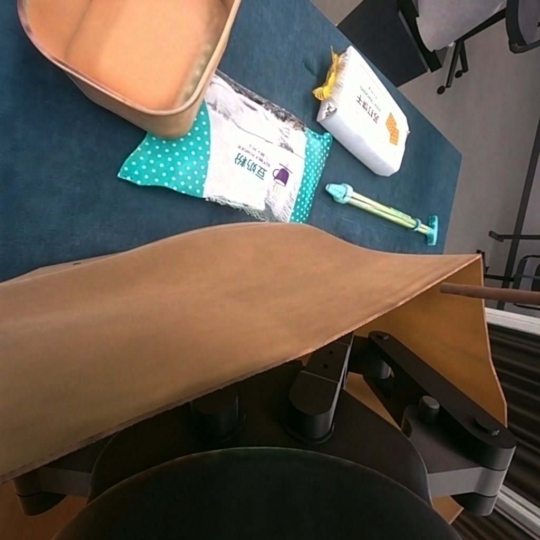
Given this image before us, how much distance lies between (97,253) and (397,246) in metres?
0.56

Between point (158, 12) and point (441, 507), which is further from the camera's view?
point (158, 12)

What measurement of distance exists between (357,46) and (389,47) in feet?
0.22

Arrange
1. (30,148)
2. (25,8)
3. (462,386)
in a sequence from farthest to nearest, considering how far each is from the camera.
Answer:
1. (30,148)
2. (25,8)
3. (462,386)

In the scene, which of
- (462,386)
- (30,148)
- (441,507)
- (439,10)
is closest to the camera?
(441,507)

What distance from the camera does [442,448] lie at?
0.06m

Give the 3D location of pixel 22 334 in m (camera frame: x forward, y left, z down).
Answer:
(0.053, 0.058, 0.015)

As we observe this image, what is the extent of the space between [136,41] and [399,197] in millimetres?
510

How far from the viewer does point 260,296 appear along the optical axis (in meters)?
0.09

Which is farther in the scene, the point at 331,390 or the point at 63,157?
the point at 63,157

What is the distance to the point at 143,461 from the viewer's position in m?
0.05

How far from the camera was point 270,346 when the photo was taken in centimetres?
5.2

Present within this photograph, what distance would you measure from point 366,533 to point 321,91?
40.1 centimetres

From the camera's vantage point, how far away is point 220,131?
0.781 feet

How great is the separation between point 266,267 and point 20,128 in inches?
9.48

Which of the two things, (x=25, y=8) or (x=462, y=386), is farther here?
(x=25, y=8)

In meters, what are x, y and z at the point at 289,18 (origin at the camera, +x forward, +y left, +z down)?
(0.298, -0.026, -0.336)

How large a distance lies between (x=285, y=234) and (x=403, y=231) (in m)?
0.48

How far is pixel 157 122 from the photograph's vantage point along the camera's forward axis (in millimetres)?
187

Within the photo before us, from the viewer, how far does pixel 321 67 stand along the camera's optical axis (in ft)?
1.11

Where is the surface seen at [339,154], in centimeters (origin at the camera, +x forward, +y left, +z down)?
(38.3, -12.0, -19.8)

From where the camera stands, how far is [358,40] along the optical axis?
0.49 meters

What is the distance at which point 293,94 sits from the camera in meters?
0.32
